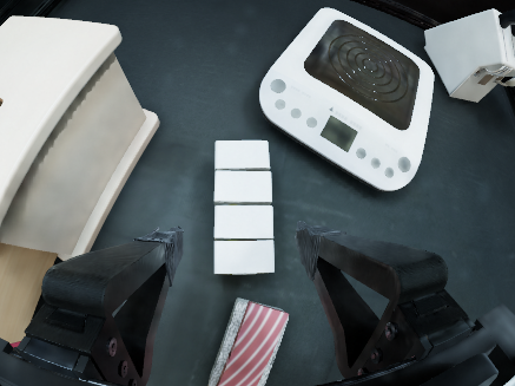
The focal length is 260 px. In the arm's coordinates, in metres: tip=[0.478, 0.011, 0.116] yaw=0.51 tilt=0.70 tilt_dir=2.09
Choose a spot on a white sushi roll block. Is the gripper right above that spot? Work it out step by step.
White sushi roll block: pixel (239, 262)
Where the gripper would land: (237, 236)
Gap right in the image ≈ 0.002 m
Gap up in the image ≈ -0.016 m
Image right, in the arm's axes = (cos(yaw), sin(yaw)) = (cos(0.51), sin(0.51)) = (0.873, 0.488)
Image up, in the arm's axes = (-sin(yaw), cos(yaw)) = (-0.488, 0.873)
Move = gap right × image right + gap up × image up = 0.002 × (0.873, 0.488) + (-0.016) × (-0.488, 0.873) = (0.010, -0.013) m
Goal = tip + move = (0.478, 0.011) + (0.010, -0.013) = (0.488, -0.002) m
Length of the move = √(0.010² + (-0.013)²) = 0.016 m
Lined up (within 0.02 m)? 0.016 < 0.02, so yes
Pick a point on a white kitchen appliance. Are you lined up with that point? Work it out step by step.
White kitchen appliance: pixel (327, 85)
Where the gripper would land: (237, 236)
Gap right in the image ≈ 0.080 m
Gap up in the image ≈ 0.121 m
Image right, in the arm's axes = (cos(yaw), sin(yaw)) = (cos(0.51), sin(0.51)) = (0.873, 0.488)
Image up, in the arm's axes = (-sin(yaw), cos(yaw)) = (-0.488, 0.873)
Move = gap right × image right + gap up × image up = 0.080 × (0.873, 0.488) + 0.121 × (-0.488, 0.873) = (0.011, 0.145) m
Goal = tip + move = (0.478, 0.011) + (0.011, 0.145) = (0.489, 0.156) m
Length of the move = √(0.011² + 0.145²) = 0.145 m
Lined up (within 0.02 m)? 0.145 ≥ 0.02, so no
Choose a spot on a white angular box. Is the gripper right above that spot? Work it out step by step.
White angular box: pixel (457, 54)
Where the gripper would land: (237, 236)
Gap right in the image ≈ 0.284 m
Gap up in the image ≈ 0.186 m
Image right, in the arm's axes = (cos(yaw), sin(yaw)) = (cos(0.51), sin(0.51)) = (0.873, 0.488)
Image up, in the arm's axes = (-sin(yaw), cos(yaw)) = (-0.488, 0.873)
Move = gap right × image right + gap up × image up = 0.284 × (0.873, 0.488) + 0.186 × (-0.488, 0.873) = (0.157, 0.301) m
Goal = tip + move = (0.478, 0.011) + (0.157, 0.301) = (0.635, 0.312) m
Length of the move = √(0.157² + 0.301²) = 0.339 m
Lined up (within 0.02 m)? 0.339 ≥ 0.02, so no
